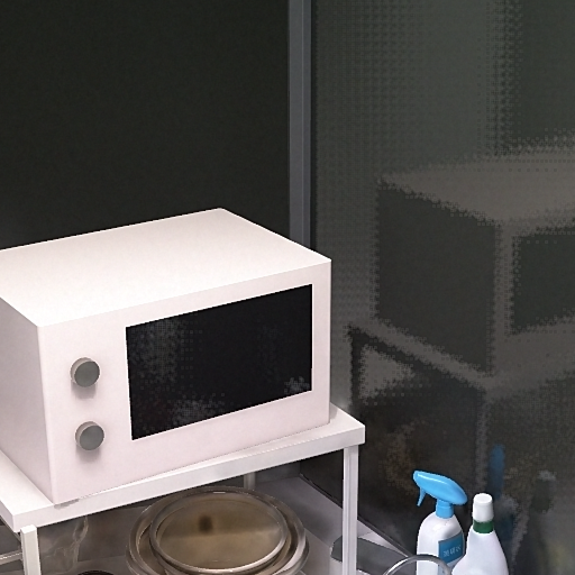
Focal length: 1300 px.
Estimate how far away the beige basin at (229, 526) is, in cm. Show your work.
True size ~ 24.3 cm
Edge pixels: (149, 534), (287, 534)
Size in pixels = 287 - 149 = 138 px
Distance = focal length * true size / size in pixels = 1300 * 24.3 / 138 = 228.9 cm
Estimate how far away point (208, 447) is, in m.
1.996
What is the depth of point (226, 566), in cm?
240.4
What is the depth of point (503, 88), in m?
1.837
